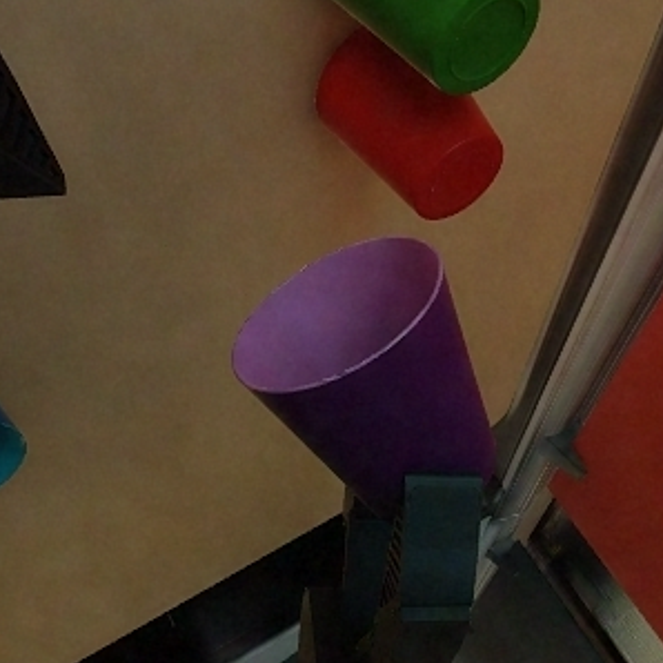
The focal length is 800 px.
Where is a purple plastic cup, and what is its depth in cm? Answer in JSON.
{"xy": [357, 317], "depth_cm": 30.3}
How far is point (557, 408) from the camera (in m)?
1.02
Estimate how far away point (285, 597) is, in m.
1.48
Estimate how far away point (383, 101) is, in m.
0.40
